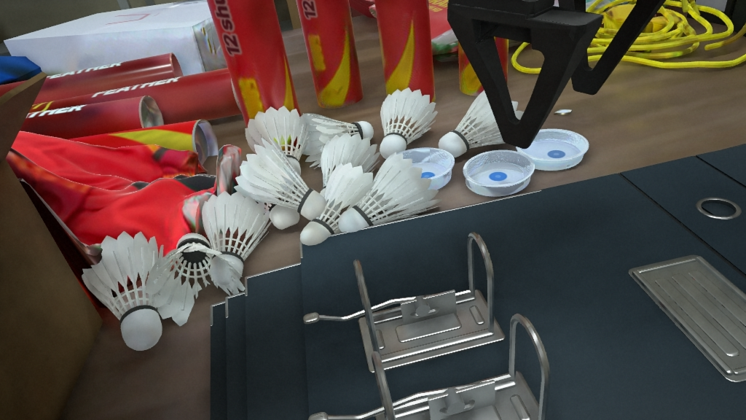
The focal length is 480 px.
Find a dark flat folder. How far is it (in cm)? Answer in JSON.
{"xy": [218, 324], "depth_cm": 33.4}
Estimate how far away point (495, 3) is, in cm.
20.6
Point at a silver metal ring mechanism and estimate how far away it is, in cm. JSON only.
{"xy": [451, 313], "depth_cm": 29.5}
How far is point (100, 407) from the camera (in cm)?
29.4
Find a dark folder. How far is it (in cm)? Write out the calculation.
Pixel: (285, 322)
Endpoints: (246, 342), (305, 341)
Apparent span = √((305 - 246)² + (342 - 341)²) = 59 px
Physical span ≈ 3.9 cm
Distance = focal length · physical span / apparent span = 480 · 3.9 / 59 = 31.7 cm
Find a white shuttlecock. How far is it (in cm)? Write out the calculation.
Pixel: (347, 185)
Endpoints: (320, 242), (360, 165)
Apparent span = √((360 - 320)² + (242 - 165)²) = 87 px
Physical span ≈ 7.5 cm
Distance = focal length · physical span / apparent span = 480 · 7.5 / 87 = 41.4 cm
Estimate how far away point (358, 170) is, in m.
0.405
